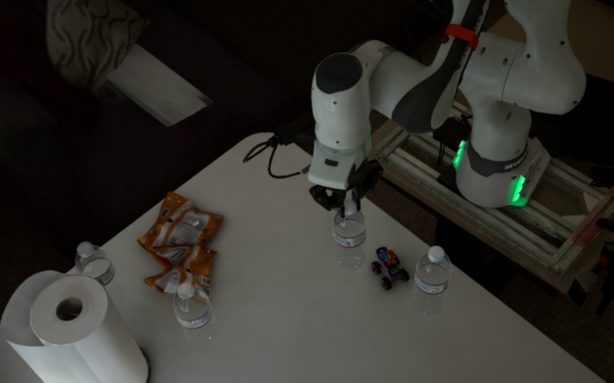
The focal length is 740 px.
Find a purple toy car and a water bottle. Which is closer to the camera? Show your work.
Purple toy car: at (393, 267), depth: about 145.7 cm
Water bottle: at (436, 277), depth: about 131.3 cm
Compare the depths: 131.3 < 145.7
Answer: water bottle
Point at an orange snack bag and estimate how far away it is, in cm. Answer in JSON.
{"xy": [180, 263], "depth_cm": 148.8}
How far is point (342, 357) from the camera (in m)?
1.399
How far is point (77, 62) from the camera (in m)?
2.177
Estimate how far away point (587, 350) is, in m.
2.165
